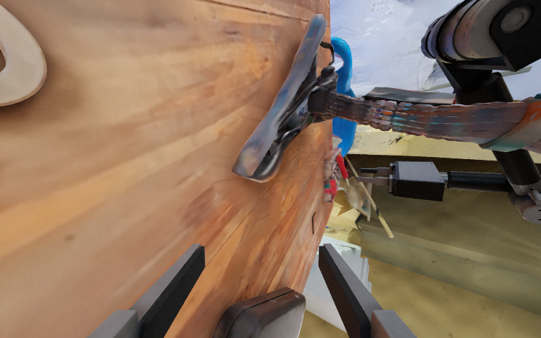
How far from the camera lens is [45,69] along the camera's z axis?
0.07 metres

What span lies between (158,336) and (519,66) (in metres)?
0.35

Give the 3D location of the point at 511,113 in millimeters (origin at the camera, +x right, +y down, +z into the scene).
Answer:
(153, -35, 108)

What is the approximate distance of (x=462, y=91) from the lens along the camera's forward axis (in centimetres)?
27.6

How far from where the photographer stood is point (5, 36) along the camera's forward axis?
2.42 inches

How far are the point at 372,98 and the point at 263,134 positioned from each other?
4.39 inches

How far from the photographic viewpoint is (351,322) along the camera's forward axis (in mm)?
57

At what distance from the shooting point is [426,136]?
141 millimetres

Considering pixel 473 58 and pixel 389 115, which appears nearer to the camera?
pixel 389 115

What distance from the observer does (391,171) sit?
19.76 inches

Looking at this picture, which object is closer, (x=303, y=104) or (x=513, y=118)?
(x=513, y=118)

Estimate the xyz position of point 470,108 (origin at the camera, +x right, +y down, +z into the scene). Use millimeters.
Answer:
(142, -43, 121)

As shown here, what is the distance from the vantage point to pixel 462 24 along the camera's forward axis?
185mm

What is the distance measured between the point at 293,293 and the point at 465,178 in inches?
17.73

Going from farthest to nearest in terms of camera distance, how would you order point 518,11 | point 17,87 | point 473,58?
point 473,58 → point 518,11 → point 17,87

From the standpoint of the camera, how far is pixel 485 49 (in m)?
0.18

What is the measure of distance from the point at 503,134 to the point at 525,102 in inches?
0.83

